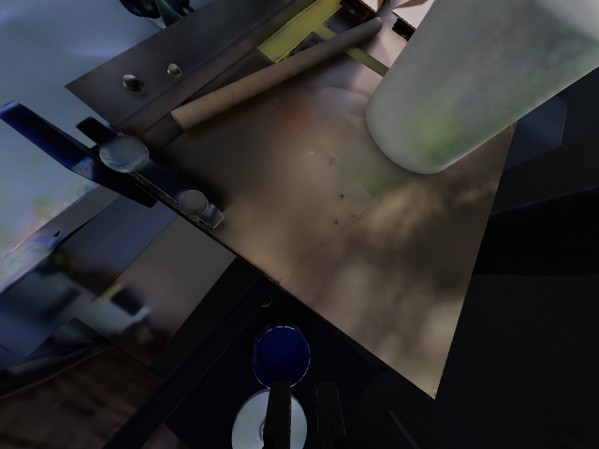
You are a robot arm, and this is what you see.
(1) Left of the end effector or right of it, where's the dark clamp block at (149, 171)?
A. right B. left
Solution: B.
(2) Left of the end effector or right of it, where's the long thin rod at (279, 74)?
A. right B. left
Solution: B.
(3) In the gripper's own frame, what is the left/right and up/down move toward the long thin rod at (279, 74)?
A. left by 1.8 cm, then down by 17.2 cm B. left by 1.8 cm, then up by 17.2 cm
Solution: B.
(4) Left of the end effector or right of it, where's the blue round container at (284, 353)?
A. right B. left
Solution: B.
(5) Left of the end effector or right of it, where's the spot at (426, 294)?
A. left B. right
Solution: B.
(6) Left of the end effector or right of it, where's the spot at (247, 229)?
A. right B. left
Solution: B.
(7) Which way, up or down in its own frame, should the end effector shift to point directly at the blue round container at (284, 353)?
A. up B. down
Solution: B.
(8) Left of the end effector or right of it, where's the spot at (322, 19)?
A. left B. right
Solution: B.
